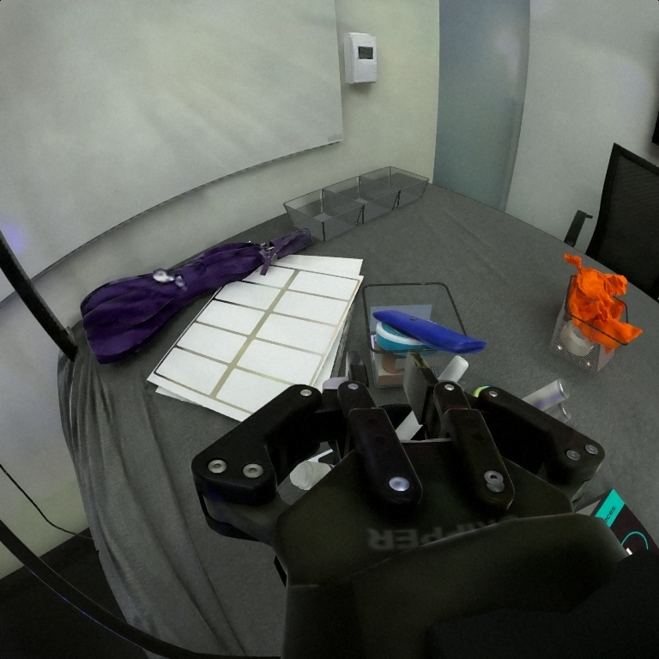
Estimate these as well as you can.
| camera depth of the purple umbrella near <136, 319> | 37.1 cm |
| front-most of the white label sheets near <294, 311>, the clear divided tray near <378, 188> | The white label sheets |
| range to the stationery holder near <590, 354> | 31.6 cm |
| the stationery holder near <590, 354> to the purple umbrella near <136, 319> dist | 59.7 cm |
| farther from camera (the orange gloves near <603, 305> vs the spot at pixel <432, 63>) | The spot at pixel <432, 63> |
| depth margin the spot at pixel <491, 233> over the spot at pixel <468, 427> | 49.2 cm |
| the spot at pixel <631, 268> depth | 86.6 cm |
